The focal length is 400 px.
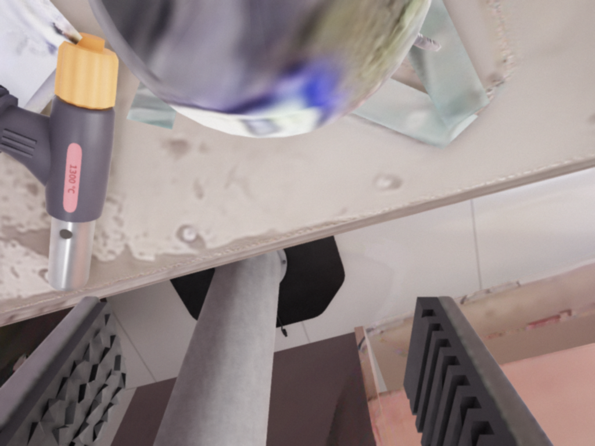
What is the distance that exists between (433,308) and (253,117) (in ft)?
0.163

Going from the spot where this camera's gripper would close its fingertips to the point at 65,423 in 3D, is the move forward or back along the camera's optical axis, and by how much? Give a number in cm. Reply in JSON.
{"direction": "back", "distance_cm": 2.0}

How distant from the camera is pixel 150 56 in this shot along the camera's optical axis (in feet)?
0.227

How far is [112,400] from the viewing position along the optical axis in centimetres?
8.0

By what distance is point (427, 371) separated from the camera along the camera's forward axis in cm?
7.3

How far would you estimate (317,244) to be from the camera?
1140 millimetres

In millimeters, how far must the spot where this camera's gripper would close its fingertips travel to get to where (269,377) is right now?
725

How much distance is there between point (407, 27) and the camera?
0.071m

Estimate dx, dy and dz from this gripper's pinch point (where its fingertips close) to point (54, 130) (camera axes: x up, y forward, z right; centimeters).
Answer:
(7.1, 11.3, -11.5)

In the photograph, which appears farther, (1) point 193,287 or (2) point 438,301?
(1) point 193,287

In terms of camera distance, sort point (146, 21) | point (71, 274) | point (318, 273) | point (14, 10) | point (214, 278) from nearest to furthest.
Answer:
point (146, 21) < point (14, 10) < point (71, 274) < point (214, 278) < point (318, 273)

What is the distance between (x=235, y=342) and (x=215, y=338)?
0.133ft

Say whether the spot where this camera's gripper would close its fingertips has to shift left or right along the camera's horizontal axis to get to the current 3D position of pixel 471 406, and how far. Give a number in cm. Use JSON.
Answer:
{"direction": "right", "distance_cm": 3.1}

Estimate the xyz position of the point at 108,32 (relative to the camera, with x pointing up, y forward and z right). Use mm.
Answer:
(35, 73, -35)

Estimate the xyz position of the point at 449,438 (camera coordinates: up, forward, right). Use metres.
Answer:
(-0.034, 0.062, 0.024)

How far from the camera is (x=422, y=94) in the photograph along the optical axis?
209 mm

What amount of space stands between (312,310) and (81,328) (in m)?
1.203

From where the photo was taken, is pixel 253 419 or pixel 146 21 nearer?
pixel 146 21

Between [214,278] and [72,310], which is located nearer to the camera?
[72,310]

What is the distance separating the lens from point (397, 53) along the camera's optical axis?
75 millimetres

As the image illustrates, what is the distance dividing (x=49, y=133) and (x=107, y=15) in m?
0.162

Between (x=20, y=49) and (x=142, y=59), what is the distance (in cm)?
17.3

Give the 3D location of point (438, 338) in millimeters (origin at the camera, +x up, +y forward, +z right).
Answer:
(-20, 68, 24)

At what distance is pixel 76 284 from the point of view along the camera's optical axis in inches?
9.64

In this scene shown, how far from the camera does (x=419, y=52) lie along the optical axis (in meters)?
0.192

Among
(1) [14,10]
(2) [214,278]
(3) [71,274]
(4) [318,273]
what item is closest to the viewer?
(1) [14,10]

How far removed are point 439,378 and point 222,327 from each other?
2.479 ft
